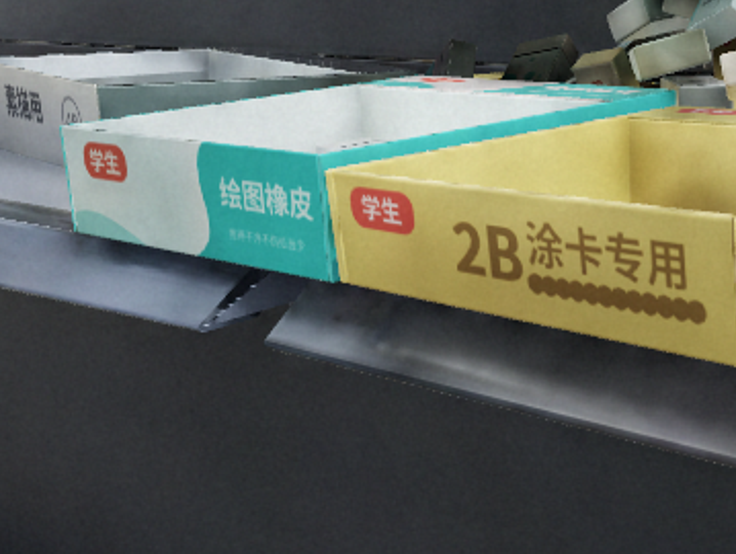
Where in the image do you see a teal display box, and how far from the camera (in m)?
(197, 171), 0.435 m

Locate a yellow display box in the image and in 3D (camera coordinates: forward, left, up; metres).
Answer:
(585, 212), at (0.340, -0.047, 0.014)

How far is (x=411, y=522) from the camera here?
2.828ft

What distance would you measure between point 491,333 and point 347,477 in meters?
0.508

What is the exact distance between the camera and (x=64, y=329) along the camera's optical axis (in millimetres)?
1052

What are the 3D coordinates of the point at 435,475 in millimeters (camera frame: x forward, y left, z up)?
(843, -36, -107)

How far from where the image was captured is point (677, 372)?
0.358 meters

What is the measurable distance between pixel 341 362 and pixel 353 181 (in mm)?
51

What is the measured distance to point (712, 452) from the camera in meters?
0.339

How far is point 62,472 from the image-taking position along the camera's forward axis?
1.086 meters

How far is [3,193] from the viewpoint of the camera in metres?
0.565

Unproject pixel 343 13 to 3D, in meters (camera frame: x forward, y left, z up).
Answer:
(0.825, 0.013, 0.140)

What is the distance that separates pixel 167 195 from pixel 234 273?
0.098 ft

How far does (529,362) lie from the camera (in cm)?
38.1

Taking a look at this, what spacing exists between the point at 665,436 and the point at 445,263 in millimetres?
68

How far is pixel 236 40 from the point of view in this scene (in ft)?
2.902
